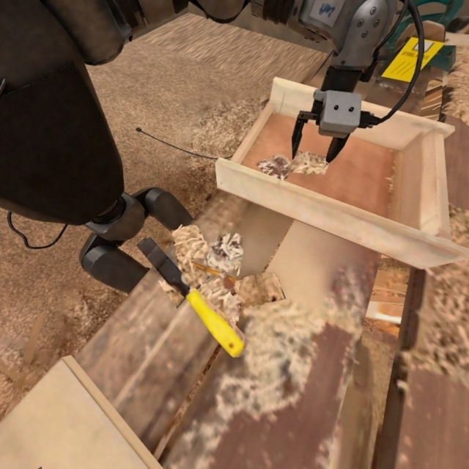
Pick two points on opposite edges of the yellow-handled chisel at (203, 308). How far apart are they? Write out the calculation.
Real span: about 26.2 cm
Opposite edges: (142, 240), (243, 352)
Span in the image = sqrt((243 - 142)^2 + (352 - 240)^2) = 151 px
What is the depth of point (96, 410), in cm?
22.8
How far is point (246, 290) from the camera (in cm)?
30.3
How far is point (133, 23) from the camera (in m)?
0.217
